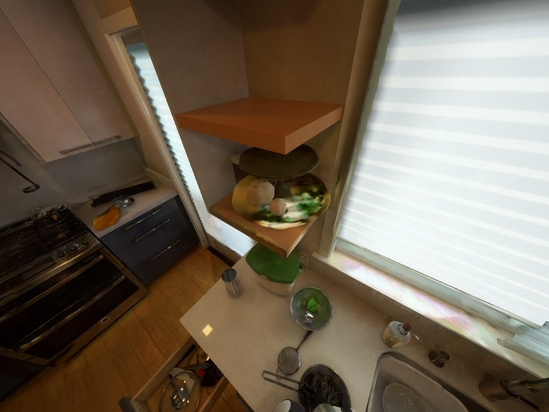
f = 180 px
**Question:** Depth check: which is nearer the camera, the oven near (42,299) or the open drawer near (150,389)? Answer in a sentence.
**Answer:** The open drawer is the nearer one.

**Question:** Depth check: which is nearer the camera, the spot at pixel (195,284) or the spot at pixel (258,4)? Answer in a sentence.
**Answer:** The spot at pixel (258,4) is the nearer one.

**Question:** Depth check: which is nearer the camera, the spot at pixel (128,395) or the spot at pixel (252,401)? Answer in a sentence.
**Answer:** The spot at pixel (252,401) is the nearer one.

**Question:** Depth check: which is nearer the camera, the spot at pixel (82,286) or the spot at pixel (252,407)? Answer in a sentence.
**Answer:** The spot at pixel (252,407) is the nearer one.

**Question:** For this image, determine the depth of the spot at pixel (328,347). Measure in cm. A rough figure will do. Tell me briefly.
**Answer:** Roughly 79 cm from the viewpoint.

